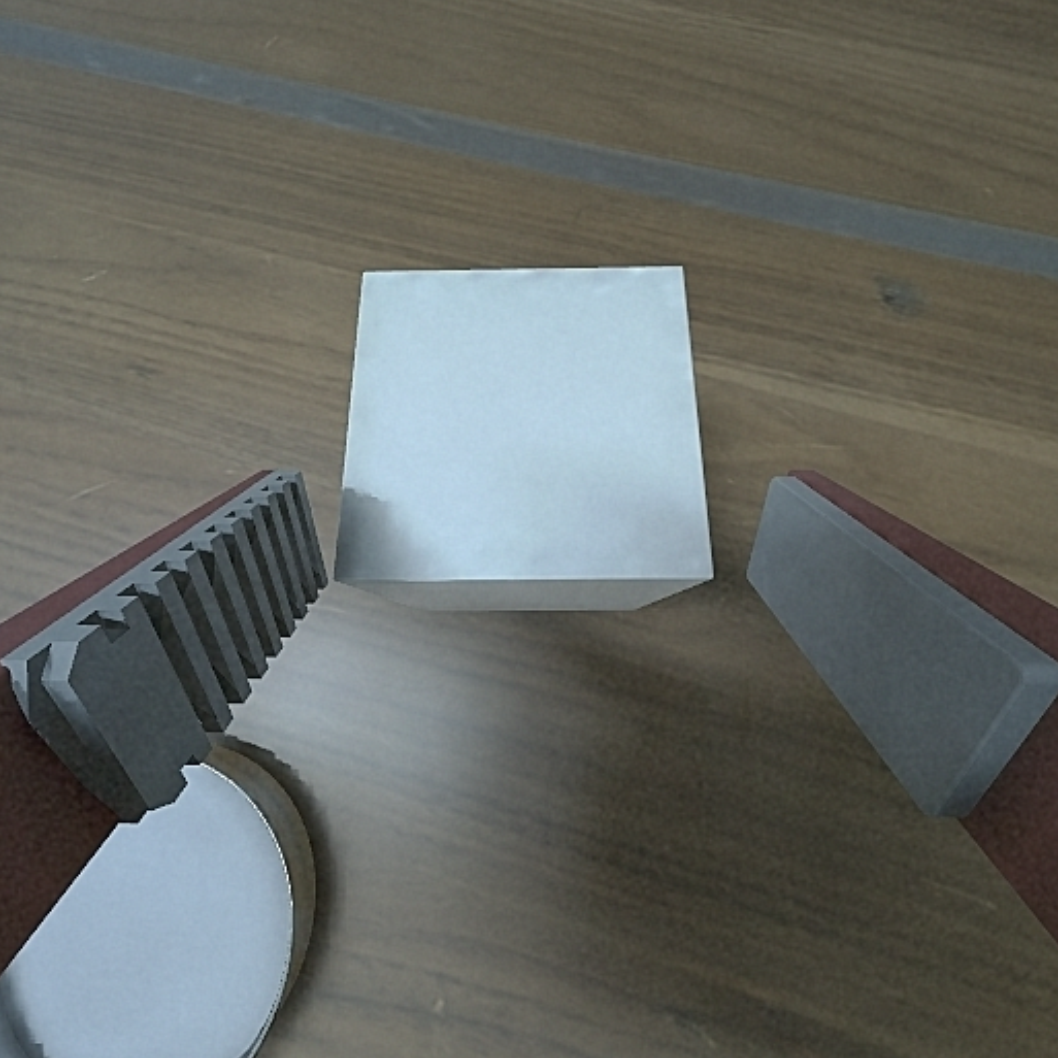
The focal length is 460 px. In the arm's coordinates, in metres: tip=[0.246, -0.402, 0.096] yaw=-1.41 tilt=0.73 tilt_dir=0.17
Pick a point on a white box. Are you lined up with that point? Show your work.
White box: pixel (481, 485)
Going straight down, the gripper lands at: (536, 539)
Gap right in the image ≈ -0.009 m
Gap up in the image ≈ 0.011 m
Image right, in the arm's axes = (cos(yaw), sin(yaw)) = (cos(-1.41), sin(-1.41)) = (0.160, -0.987)
Image up, in the arm's axes = (-sin(yaw), cos(yaw)) = (0.987, 0.160)
Move = gap right * image right + gap up * image up = -0.009 * (0.160, -0.987) + 0.011 * (0.987, 0.160) = (0.009, 0.011) m
New position = tip + move = (0.246, -0.402) + (0.009, 0.011) = (0.255, -0.391) m
Length of the move = sqrt(0.009^2 + 0.011^2) = 0.014 m
Lined up (within 0.02 m)? 0.014 < 0.02, so yes
